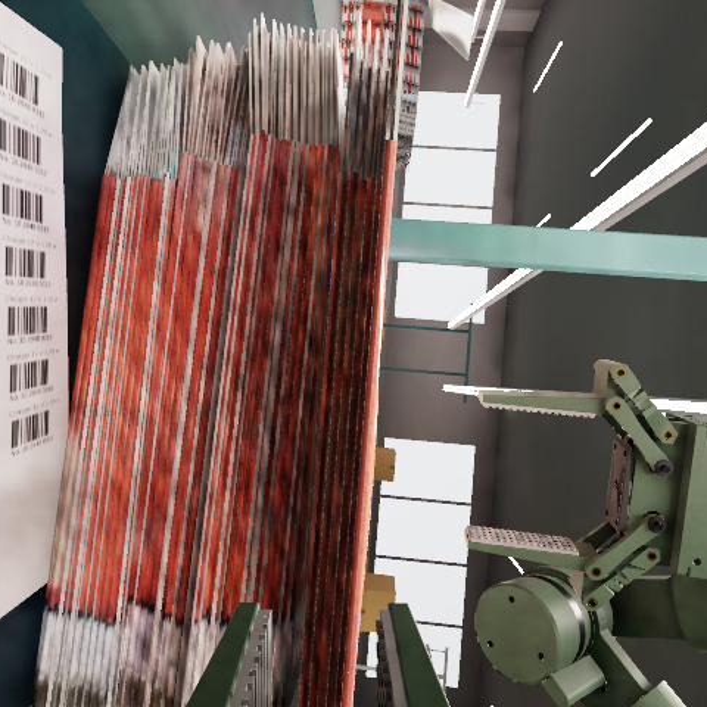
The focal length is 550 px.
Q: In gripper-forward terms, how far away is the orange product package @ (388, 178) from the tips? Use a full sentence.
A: Counting only the direction the gripper points, the orange product package @ (388, 178) is ahead of the jaw tips by 34mm.
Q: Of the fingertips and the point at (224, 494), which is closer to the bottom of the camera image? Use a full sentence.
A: The fingertips are closer to the bottom edge than the point at (224, 494).
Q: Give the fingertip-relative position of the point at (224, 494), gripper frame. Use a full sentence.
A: For the jaws to reach the point at (224, 494), they need to travel 48mm left, 4mm up and 121mm forward.
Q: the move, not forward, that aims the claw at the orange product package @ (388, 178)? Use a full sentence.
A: Aligning the claw with the orange product package @ (388, 178) in the gripper's own frame takes 18mm right and 120mm up.
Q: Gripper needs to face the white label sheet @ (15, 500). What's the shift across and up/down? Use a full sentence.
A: In the plane perpendicular to the gripper's axis, the tool must move to align with the white label sheet by 144mm left and 0mm up.
